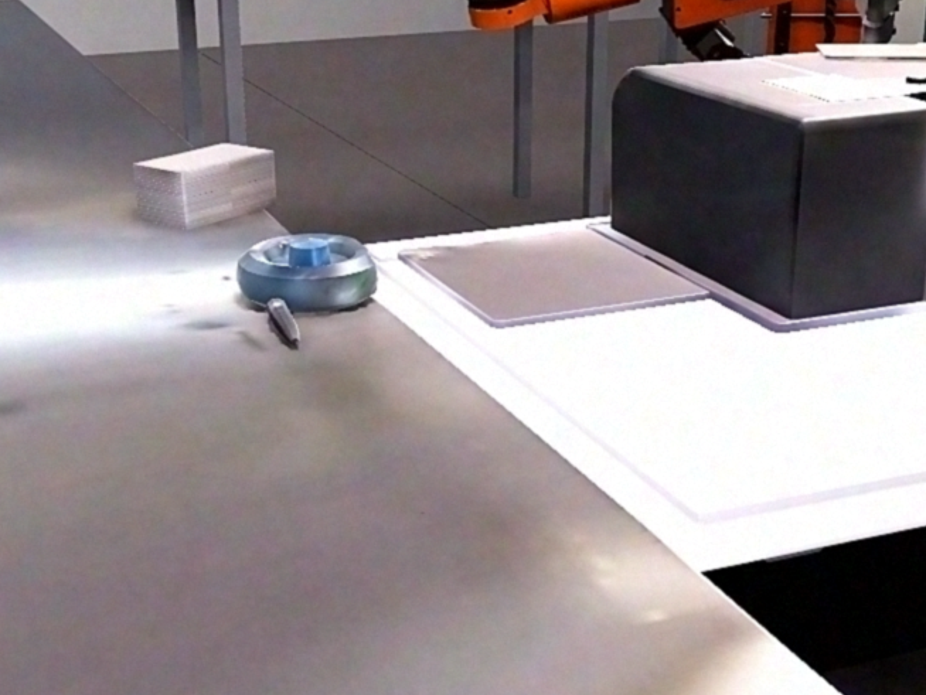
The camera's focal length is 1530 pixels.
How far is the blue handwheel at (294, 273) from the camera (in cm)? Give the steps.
Real span ≈ 10.9 cm
Opposite edges: (236, 273), (376, 273)
Span in pixels = 376 − 236 = 140 px
Distance = focal length × real span / span in pixels = 1530 × 10.9 / 140 = 119.1 cm
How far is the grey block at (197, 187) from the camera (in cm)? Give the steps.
Real span ≈ 13.5 cm
Opposite edges: (137, 201), (274, 170)
Span in pixels = √((274 − 137)² + (201 − 170)²) = 140 px
Distance = focal length × real span / span in pixels = 1530 × 13.5 / 140 = 147.5 cm
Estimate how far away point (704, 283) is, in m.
1.107
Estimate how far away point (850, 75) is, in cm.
114.5
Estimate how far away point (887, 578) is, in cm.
97.6
